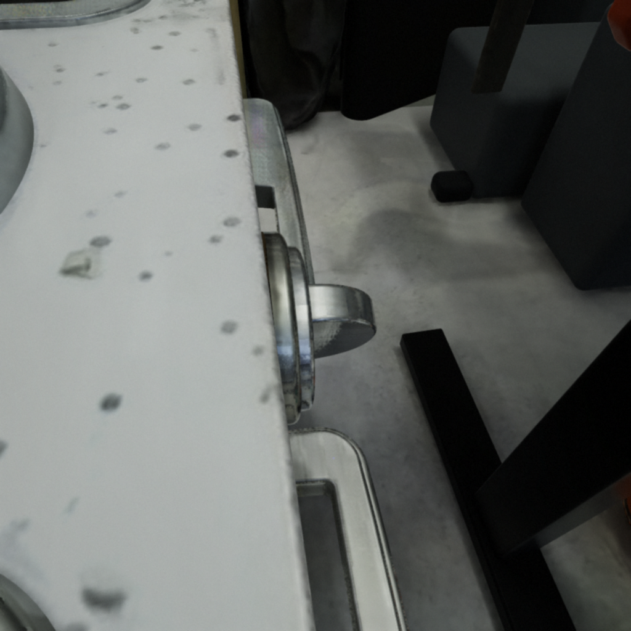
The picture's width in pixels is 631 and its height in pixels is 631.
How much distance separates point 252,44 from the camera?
3.347 feet

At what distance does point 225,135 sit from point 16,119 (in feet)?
0.14

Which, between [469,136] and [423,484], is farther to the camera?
[469,136]

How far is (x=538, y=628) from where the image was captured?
492 mm

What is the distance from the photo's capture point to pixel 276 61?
3.360 feet

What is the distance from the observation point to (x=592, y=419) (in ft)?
1.12

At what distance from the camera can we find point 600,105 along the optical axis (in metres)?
0.73

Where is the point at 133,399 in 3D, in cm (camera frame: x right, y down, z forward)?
(-2.5, 1.1, 6.3)

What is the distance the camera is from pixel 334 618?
1.722 feet

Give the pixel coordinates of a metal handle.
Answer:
(317, 447)

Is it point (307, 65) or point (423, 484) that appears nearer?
point (423, 484)

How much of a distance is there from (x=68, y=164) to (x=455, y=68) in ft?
3.54

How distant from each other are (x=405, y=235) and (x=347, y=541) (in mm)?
814

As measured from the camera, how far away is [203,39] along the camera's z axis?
13.7 cm

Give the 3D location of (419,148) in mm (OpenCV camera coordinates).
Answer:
(255, -408, 1129)

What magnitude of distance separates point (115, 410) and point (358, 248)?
0.86 m

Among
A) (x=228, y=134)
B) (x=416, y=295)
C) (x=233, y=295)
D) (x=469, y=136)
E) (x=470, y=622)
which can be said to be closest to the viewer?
(x=233, y=295)

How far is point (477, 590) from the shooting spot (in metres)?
0.54
